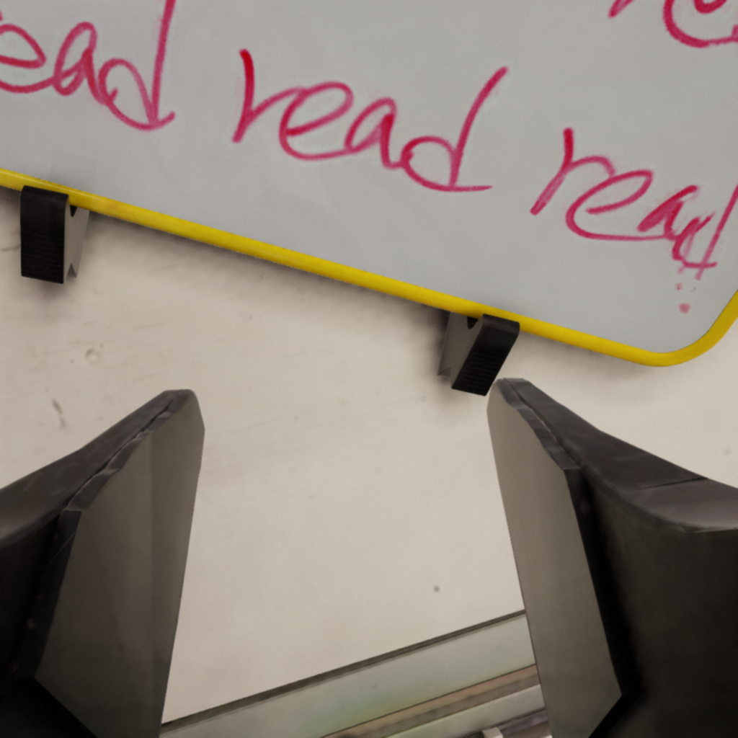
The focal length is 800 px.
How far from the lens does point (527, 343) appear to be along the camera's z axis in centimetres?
30.2

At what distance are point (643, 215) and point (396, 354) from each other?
9.8 centimetres

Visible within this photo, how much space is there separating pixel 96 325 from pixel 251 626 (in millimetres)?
120

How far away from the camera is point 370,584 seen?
11.57 inches

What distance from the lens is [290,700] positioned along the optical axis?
0.309 m

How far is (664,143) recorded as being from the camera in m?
0.234

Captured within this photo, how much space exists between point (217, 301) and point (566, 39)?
0.142 meters

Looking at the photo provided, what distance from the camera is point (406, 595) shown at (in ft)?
0.971

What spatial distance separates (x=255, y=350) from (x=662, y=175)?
146 mm

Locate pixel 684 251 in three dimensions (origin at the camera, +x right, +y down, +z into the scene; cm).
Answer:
(10.1, -3.7, 25.6)

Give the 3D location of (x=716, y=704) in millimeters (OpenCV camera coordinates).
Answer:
(29, 28, 66)

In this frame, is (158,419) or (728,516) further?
(158,419)

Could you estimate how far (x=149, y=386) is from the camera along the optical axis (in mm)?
280

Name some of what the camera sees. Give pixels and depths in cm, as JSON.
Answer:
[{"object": "whiteboard stand", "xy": [58, 222], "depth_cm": 24.0}]

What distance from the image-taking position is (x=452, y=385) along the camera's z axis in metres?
0.275

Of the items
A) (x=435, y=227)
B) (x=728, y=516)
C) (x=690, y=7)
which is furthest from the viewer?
(x=435, y=227)

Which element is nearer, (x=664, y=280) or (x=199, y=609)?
(x=664, y=280)

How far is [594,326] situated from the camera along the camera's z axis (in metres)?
0.275
